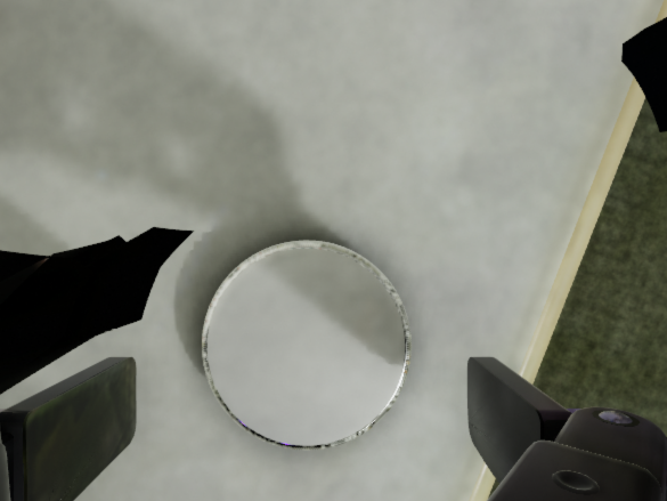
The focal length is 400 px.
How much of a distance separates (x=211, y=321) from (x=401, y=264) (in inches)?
2.46

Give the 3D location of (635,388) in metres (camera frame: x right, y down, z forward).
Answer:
(0.434, 0.199, 0.580)

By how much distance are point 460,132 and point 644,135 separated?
2.000ft

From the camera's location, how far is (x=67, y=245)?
133mm

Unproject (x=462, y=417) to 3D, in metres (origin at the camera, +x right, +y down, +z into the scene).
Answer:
(0.043, 0.055, 0.134)

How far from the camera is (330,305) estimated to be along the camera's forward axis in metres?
0.120

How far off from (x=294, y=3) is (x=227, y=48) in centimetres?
2.7

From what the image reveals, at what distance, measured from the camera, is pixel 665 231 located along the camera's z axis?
574 millimetres

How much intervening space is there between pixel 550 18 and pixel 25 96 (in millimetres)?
175

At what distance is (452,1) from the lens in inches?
5.15

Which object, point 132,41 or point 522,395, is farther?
point 132,41

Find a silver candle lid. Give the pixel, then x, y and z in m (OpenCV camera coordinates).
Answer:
(294, 338), at (-0.011, 0.026, 0.120)

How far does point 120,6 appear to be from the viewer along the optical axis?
13.2 centimetres

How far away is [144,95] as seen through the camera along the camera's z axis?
0.434 feet

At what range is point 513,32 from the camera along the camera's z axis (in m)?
0.131

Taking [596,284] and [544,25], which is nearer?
[544,25]

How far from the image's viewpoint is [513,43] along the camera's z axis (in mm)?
131

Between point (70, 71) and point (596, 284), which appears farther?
point (596, 284)
